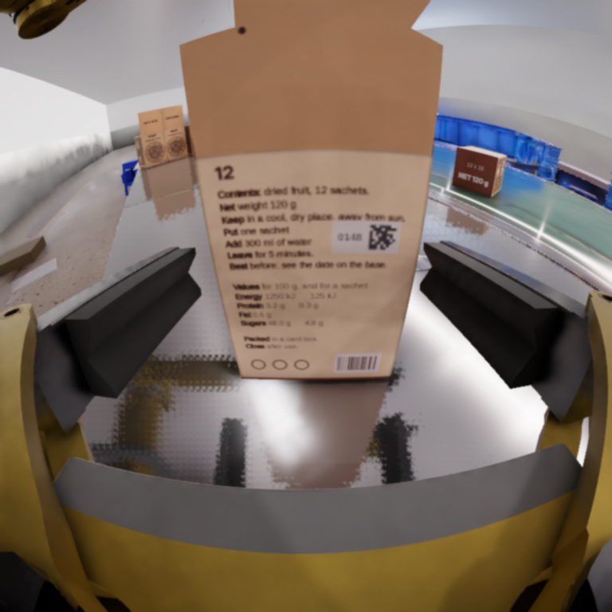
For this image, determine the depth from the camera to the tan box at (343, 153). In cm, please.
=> It's roughly 7.9 centimetres from the lens.
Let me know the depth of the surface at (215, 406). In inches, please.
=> Around 5.1 inches.
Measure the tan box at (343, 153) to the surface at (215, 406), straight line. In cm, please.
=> 11.8 centimetres or so.
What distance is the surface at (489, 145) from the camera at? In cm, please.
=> Its depth is about 93.0 centimetres.
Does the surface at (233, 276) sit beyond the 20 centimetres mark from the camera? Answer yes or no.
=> No.
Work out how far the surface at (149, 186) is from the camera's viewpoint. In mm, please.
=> I'd say 513 millimetres.
